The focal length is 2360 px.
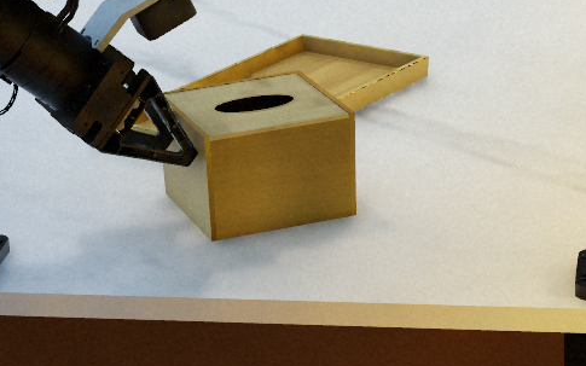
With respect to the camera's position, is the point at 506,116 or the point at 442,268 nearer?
the point at 442,268

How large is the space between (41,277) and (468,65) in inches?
22.25

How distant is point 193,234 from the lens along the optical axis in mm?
1769

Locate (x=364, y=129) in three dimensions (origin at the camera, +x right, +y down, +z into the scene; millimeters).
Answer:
(60, -44, 1973)

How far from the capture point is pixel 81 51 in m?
1.70

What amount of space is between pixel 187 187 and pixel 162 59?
413 mm

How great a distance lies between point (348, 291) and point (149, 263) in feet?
0.52

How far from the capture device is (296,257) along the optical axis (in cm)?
171.7

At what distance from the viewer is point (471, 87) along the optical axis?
6.773ft

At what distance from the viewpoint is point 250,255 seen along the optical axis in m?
1.73

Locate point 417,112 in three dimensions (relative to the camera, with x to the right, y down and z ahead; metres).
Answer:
(0.106, -0.060, 2.007)

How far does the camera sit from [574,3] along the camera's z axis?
229.2 cm

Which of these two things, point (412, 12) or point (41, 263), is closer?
point (41, 263)

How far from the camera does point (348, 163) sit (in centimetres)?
177.2

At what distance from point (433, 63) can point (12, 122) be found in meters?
0.39

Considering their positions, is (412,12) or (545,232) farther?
(412,12)

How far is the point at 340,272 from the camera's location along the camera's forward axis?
5.539ft

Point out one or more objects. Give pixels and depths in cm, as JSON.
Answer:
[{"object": "light wooden tissue box", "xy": [272, 137], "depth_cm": 174.0}]
